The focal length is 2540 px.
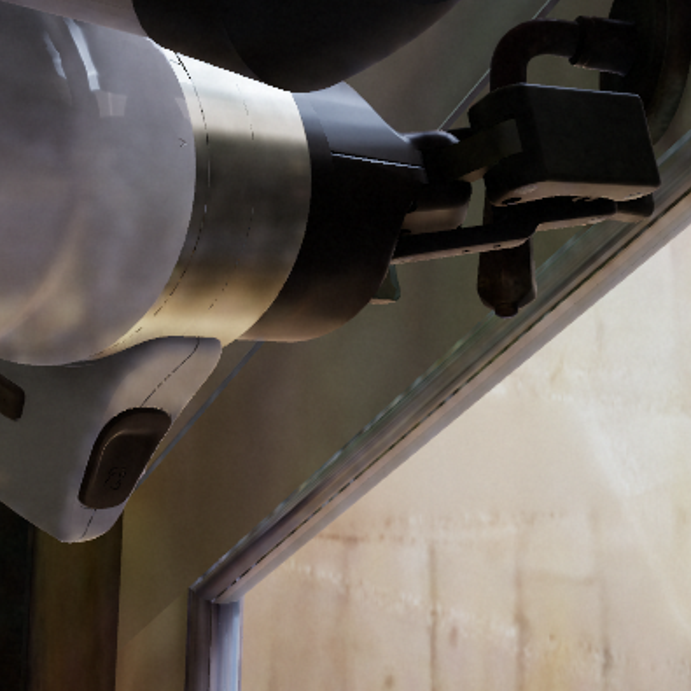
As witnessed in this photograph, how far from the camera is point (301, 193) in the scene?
608mm

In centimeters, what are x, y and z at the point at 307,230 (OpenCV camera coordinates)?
(-0.9, -2.8, 62.6)

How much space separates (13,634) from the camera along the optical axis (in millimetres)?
1708

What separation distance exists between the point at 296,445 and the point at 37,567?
46.7 cm

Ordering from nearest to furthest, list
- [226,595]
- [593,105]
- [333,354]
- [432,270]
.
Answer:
[593,105] → [432,270] → [333,354] → [226,595]

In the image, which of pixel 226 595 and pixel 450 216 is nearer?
pixel 450 216

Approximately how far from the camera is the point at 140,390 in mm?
610

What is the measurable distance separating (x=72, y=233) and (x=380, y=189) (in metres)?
0.126

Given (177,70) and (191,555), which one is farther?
(191,555)

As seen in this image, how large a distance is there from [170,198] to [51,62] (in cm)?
4.6

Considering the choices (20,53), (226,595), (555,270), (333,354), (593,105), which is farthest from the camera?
(226,595)

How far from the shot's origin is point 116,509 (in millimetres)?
638

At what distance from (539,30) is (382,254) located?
0.738ft

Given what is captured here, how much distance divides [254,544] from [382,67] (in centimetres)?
29.3

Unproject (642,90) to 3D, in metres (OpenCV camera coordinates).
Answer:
(0.100, -0.086, 0.856)

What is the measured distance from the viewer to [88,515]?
0.630 m

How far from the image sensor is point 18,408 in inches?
24.47

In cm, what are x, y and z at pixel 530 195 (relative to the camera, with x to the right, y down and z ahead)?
(4.9, -3.9, 66.8)

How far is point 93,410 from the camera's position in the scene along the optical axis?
60.6cm

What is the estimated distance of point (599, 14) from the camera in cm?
93.1

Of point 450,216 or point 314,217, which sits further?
point 450,216

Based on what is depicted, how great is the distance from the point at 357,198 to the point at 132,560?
1039 millimetres

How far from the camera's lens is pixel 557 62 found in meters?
0.969
